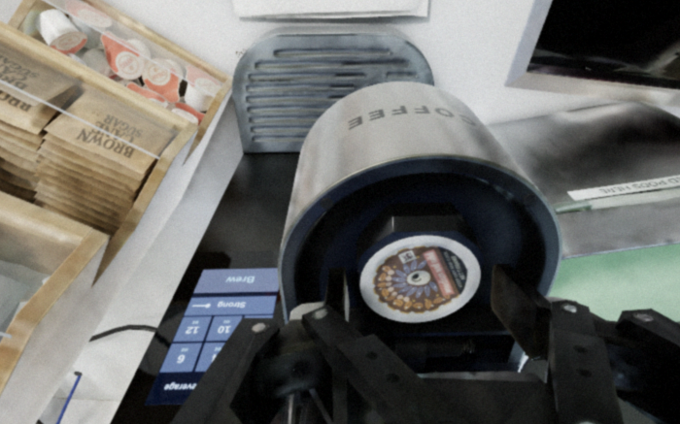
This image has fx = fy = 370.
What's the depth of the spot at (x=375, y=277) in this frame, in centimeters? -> 15.6 cm, roughly.
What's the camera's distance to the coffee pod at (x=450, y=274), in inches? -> About 6.2 in.
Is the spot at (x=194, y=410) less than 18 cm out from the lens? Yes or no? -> Yes.
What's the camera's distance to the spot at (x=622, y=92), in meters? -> Depth: 0.402 m.
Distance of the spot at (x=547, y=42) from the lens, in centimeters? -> Somewhere near 64.6 cm.
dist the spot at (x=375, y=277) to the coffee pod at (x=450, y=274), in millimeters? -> My estimate is 32 mm.
